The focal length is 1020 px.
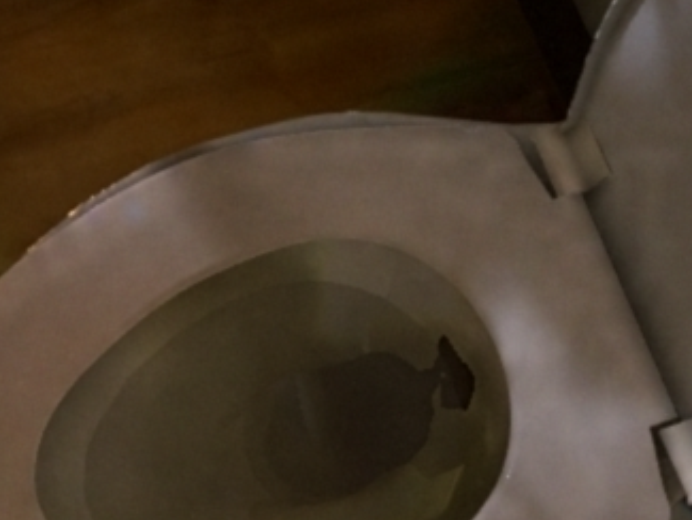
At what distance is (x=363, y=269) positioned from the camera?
790 mm

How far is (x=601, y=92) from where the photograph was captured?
2.138ft

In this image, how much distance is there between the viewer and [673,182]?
0.62 m

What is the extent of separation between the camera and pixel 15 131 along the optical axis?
3.473 feet

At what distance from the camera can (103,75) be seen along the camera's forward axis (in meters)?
1.10

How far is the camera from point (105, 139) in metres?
1.08

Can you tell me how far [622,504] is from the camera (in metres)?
0.62

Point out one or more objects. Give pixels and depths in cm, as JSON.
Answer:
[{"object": "toilet seat", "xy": [539, 288], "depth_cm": 65.8}]
